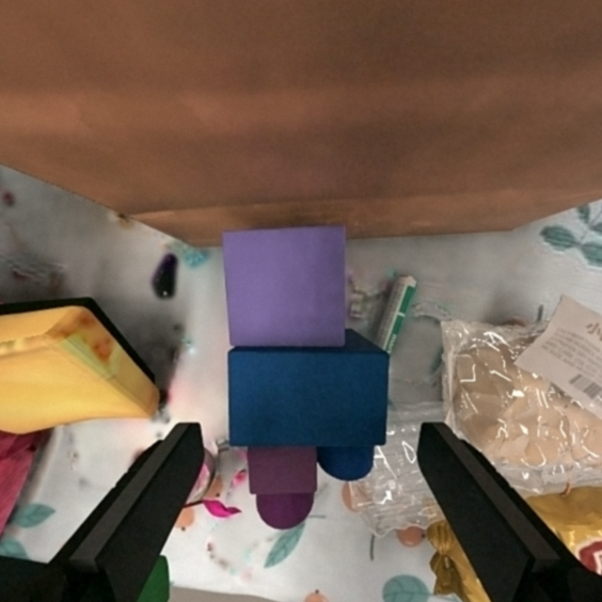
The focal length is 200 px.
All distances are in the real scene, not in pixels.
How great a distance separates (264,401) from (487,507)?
0.228 feet

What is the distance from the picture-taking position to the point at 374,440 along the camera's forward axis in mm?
77

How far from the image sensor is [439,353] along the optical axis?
13.8 cm

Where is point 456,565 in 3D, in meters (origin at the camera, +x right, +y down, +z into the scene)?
(0.091, 0.154, 0.107)

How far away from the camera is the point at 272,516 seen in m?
0.08

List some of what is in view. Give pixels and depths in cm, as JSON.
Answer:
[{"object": "yellow sponge", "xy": [66, 369], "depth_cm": 8.5}]

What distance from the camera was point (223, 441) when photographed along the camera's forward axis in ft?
0.47

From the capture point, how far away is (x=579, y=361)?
87 millimetres

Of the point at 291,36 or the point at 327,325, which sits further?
the point at 327,325

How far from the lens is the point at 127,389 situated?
4.39 inches

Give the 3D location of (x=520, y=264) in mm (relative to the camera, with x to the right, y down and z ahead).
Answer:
(155, -24, 136)

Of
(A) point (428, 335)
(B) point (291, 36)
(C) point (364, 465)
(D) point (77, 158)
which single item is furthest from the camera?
(A) point (428, 335)

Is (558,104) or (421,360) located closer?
(558,104)

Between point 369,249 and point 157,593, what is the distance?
20.9 cm

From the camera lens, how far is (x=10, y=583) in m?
0.21

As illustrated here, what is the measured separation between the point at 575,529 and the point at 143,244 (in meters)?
0.30

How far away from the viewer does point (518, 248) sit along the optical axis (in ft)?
0.45

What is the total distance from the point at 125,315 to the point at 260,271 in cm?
12.6
